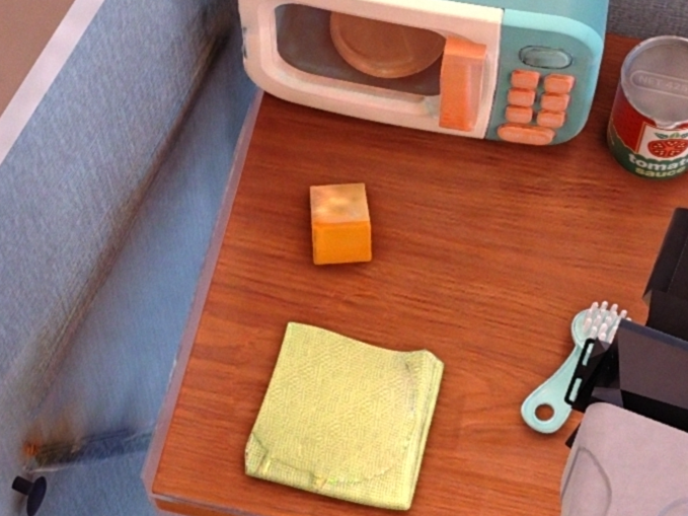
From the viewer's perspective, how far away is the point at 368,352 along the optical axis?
1.244 meters

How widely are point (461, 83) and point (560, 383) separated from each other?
20.3 cm

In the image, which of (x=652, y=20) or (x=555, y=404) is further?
(x=652, y=20)

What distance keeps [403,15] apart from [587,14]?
0.113 metres

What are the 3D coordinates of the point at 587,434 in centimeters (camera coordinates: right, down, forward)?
(10.3, 7.5, 81.5)

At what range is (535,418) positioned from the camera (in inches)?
48.25

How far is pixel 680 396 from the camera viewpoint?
834mm

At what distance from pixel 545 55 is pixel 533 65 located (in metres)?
0.015

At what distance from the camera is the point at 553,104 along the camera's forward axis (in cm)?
125.2

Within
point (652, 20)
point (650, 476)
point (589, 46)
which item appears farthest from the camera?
point (652, 20)

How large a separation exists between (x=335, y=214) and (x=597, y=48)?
0.206 meters

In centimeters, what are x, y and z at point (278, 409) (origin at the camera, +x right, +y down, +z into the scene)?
(-4.2, 9.6, 122.8)

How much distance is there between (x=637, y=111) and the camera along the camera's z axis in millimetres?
1234

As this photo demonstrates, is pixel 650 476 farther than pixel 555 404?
No

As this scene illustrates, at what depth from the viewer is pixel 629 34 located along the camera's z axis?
1.363 m

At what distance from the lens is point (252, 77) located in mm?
1308

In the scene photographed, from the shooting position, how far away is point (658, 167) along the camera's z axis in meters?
1.286
